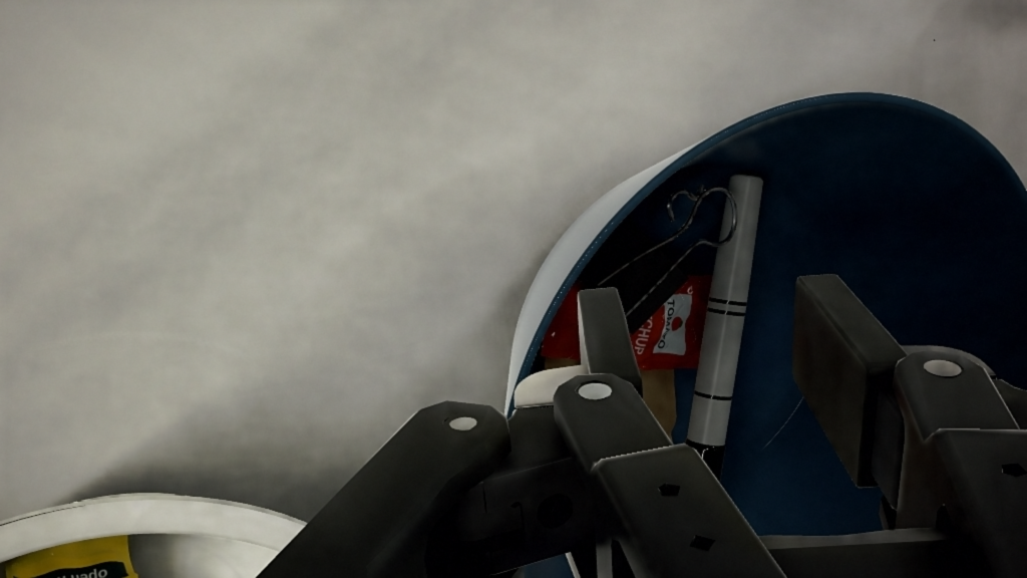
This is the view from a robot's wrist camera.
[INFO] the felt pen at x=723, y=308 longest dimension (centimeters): 8.3
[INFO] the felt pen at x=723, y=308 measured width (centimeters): 1.1
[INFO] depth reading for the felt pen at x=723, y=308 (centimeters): 27.2
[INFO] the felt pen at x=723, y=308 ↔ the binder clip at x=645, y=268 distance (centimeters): 2.7
